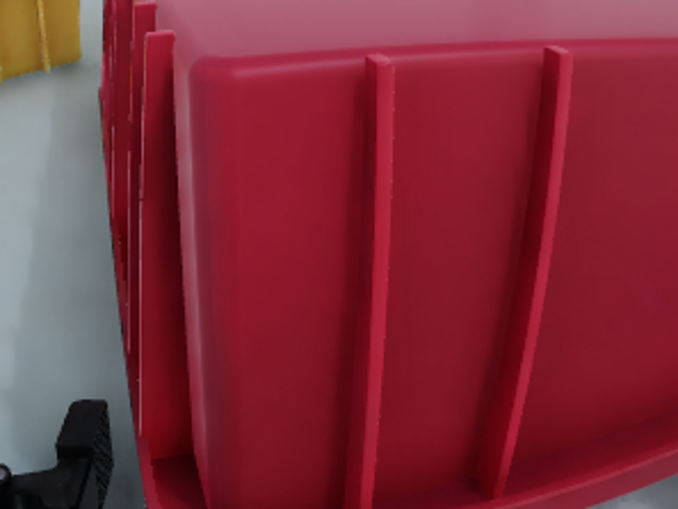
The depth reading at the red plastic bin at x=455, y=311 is 10 centimeters.
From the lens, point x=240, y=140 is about 7 centimeters away.
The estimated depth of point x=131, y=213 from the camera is 12 centimeters.
